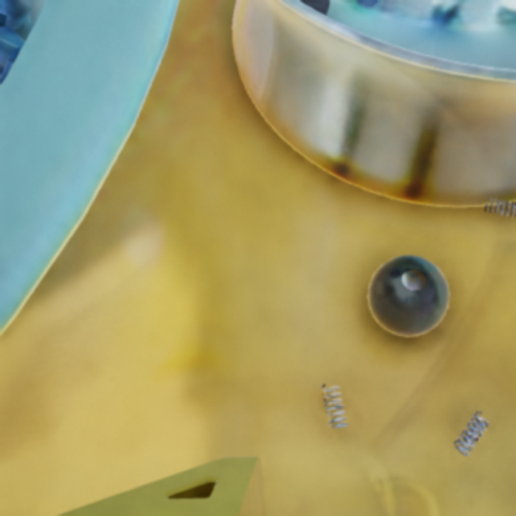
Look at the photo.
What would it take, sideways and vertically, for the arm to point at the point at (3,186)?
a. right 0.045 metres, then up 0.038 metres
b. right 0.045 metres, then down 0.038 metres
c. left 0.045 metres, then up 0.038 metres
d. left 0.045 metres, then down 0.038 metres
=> c.
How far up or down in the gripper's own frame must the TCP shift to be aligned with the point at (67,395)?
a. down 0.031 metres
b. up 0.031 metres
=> a.
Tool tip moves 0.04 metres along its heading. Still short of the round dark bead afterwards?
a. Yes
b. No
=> a.
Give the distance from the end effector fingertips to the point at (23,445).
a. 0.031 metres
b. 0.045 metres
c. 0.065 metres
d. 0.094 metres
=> d.
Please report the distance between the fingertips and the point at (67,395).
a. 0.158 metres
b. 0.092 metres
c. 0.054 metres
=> b.
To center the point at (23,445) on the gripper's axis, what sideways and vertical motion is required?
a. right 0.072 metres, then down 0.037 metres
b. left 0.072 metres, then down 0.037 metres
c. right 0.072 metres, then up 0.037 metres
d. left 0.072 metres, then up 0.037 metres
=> b.
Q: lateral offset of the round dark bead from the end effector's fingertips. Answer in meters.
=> right 0.010 metres
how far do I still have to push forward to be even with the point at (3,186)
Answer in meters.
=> 0.006 metres
